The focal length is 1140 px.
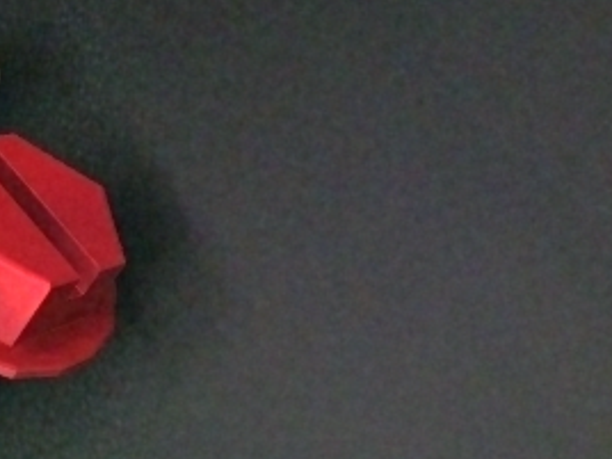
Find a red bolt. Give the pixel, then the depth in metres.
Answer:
(19, 266), 0.140 metres

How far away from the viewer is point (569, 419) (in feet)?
0.43

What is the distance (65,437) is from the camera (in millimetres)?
163

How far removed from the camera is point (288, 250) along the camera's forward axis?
0.16 meters

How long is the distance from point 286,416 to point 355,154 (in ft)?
0.12

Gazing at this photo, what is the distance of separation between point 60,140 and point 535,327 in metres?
0.08

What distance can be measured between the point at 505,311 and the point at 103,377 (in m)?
0.06

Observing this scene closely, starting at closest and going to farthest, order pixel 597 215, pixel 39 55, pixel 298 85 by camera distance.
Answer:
pixel 597 215, pixel 298 85, pixel 39 55

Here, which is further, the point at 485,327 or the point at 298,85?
the point at 298,85

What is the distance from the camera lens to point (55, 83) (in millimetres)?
184

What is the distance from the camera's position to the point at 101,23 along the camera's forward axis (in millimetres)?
184

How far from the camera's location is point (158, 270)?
165mm

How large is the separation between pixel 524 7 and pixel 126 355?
0.239 feet

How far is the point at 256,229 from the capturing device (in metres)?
0.16

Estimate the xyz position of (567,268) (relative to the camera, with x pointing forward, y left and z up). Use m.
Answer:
(0.138, -0.032, -0.005)

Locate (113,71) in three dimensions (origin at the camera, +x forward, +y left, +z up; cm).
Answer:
(18.0, 3.0, 2.4)

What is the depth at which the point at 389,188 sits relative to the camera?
152 mm
